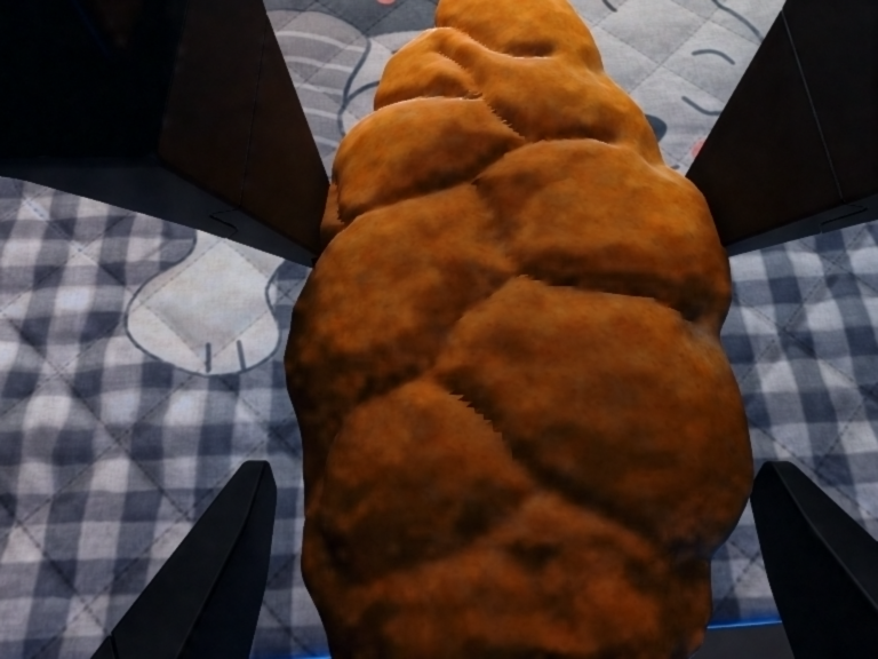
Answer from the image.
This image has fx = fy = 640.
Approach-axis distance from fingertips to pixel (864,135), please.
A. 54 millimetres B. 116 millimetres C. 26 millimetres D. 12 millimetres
D
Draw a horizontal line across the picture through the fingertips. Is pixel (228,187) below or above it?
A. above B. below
A
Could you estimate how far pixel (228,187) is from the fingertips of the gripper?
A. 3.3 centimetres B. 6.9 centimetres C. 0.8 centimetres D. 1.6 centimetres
B
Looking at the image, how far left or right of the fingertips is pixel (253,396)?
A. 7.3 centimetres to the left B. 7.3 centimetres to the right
A
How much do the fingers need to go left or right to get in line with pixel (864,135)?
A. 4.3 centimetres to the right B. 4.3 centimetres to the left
A
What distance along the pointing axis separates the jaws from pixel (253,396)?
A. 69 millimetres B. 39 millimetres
A
